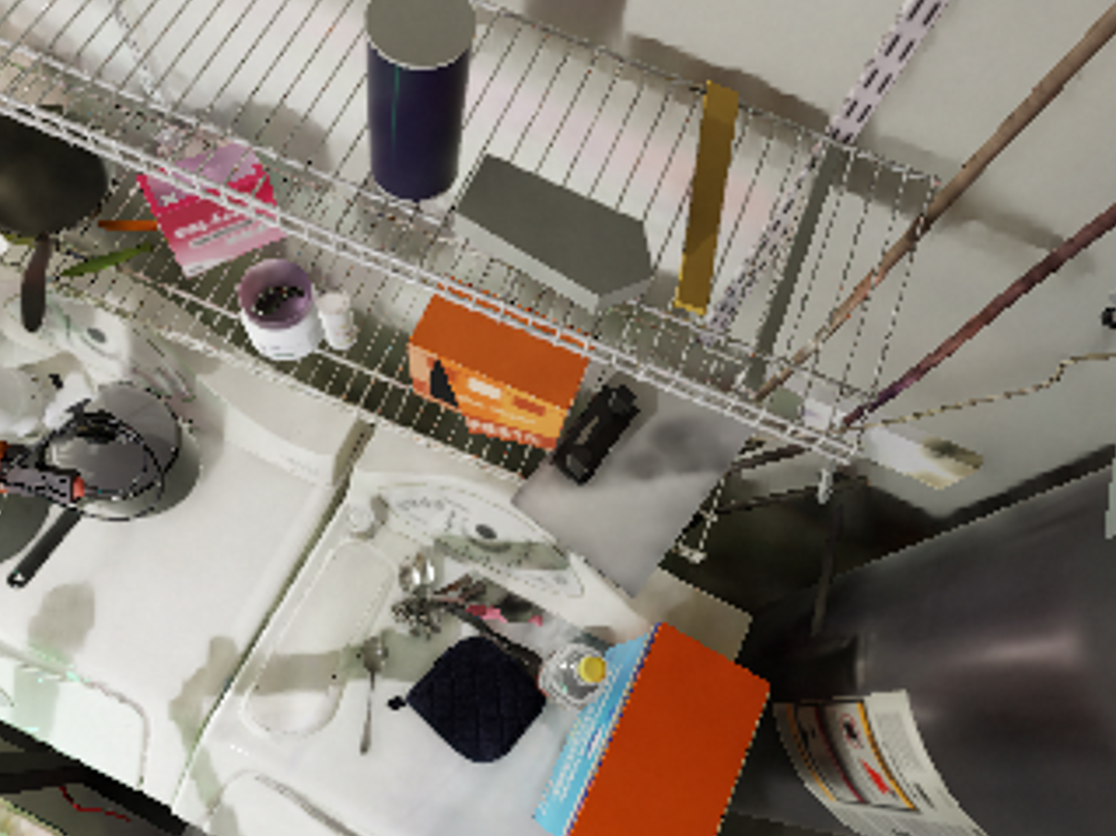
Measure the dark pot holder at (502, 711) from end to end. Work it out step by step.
Physical span ≈ 17.6 cm
Endpoints: (434, 666), (514, 746)
Span in pixels = √((514 - 434)² + (746 - 666)²) = 113 px
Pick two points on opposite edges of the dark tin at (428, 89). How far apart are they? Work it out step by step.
Physical span ≈ 7.2 cm
Endpoints: (368, 89), (467, 89)
Span in pixels = 467 - 368 = 99 px
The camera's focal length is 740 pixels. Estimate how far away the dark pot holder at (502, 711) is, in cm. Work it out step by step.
Depth = focal length · physical span / span in pixels = 740 · 17.6 / 113 = 115.3 cm
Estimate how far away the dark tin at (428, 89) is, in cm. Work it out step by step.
Depth = focal length · physical span / span in pixels = 740 · 7.2 / 99 = 53.8 cm
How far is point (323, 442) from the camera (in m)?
1.209
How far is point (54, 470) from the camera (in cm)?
90.3
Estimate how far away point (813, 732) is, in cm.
112.9
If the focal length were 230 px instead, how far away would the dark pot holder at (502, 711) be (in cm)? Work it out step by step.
Depth = focal length · physical span / span in pixels = 230 · 17.6 / 113 = 35.8 cm
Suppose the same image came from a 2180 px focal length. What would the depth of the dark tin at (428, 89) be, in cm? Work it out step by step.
Depth = focal length · physical span / span in pixels = 2180 · 7.2 / 99 = 158.5 cm
